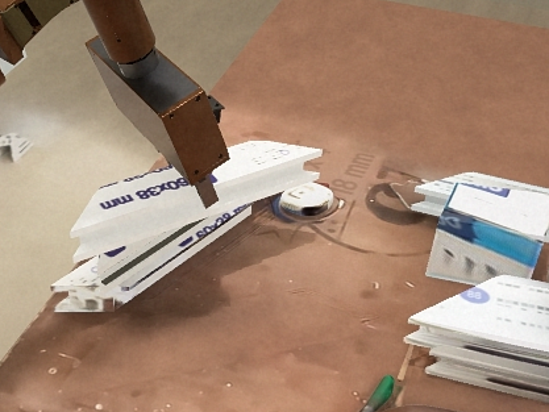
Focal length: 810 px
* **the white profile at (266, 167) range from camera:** 33 inches
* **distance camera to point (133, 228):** 31 inches
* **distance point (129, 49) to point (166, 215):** 8 inches
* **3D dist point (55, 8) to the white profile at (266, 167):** 12 inches
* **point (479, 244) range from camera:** 35 inches
